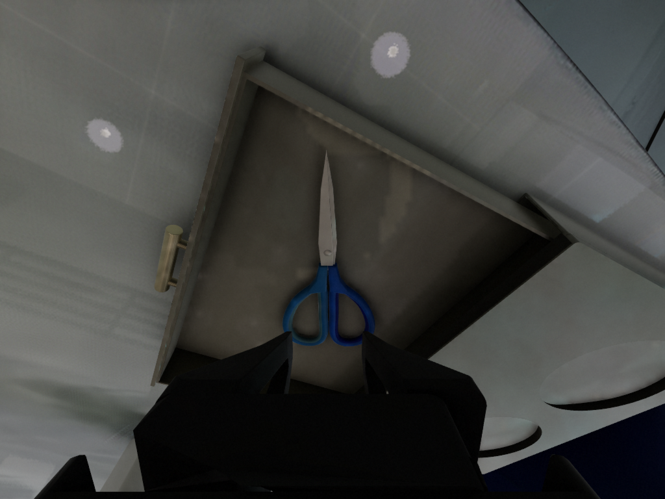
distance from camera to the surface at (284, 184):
15.8 centimetres
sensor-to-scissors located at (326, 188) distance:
15.4 centimetres
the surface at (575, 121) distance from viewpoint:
14.1 centimetres
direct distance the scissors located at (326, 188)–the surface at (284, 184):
2.3 centimetres
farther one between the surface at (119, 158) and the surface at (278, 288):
The surface at (278, 288)
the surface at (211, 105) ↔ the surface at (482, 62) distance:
12.0 centimetres
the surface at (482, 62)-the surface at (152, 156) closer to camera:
The surface at (482, 62)
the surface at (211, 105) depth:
13.9 centimetres
